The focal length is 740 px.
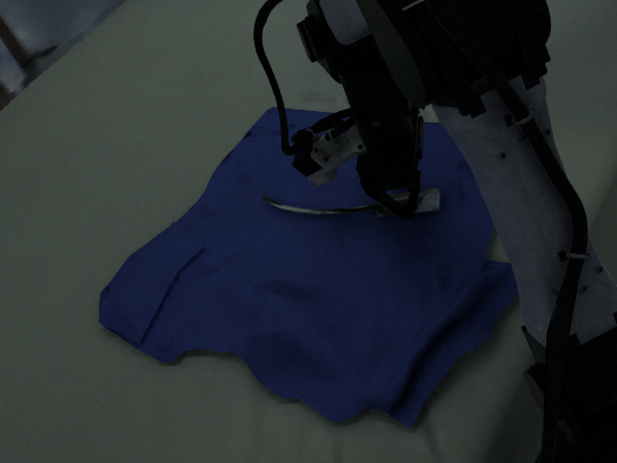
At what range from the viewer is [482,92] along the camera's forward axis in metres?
0.476

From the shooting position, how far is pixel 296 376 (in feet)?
2.523

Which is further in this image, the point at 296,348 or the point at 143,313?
the point at 143,313

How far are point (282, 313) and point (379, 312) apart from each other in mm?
111

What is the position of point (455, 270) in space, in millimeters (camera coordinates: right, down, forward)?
(158, 42, 803)

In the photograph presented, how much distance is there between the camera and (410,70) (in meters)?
0.470

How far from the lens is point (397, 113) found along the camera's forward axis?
0.775 metres

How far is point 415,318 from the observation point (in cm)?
76.1

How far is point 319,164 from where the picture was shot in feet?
2.764

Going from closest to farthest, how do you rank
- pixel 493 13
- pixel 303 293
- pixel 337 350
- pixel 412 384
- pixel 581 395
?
1. pixel 493 13
2. pixel 581 395
3. pixel 412 384
4. pixel 337 350
5. pixel 303 293

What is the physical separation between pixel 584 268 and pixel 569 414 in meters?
0.114

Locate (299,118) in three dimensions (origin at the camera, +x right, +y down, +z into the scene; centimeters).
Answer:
(-1.3, -16.8, 109.4)

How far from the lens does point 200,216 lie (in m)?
1.003

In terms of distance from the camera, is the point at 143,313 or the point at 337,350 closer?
the point at 337,350

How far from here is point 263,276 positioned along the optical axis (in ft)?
2.853

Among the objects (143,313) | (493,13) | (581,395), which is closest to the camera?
(493,13)

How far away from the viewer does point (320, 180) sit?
2.838 feet

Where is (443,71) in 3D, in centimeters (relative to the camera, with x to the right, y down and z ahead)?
(8.3, -9.9, 45.8)

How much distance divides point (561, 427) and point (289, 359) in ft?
0.987

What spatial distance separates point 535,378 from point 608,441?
78 mm

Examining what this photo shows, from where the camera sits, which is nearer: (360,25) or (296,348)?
(360,25)

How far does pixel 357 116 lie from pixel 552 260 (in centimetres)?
32.7

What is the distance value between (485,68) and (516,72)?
0.046 m
